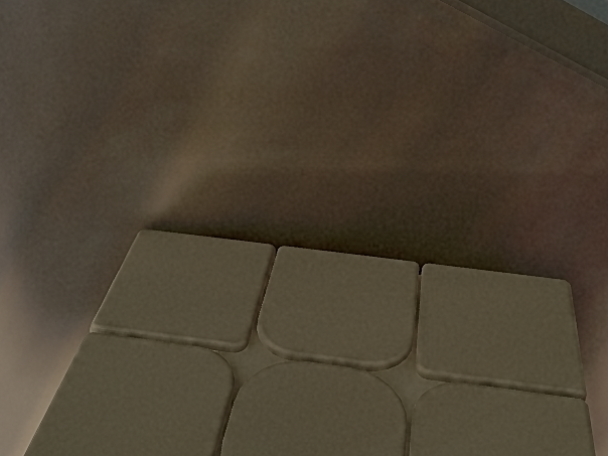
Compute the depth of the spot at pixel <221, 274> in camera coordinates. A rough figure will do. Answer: 10 cm from the camera.
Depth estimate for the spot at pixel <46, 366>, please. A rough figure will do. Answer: Somewhere near 13 cm.
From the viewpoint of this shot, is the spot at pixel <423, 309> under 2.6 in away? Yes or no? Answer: No
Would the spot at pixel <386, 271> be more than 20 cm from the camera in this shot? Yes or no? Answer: No
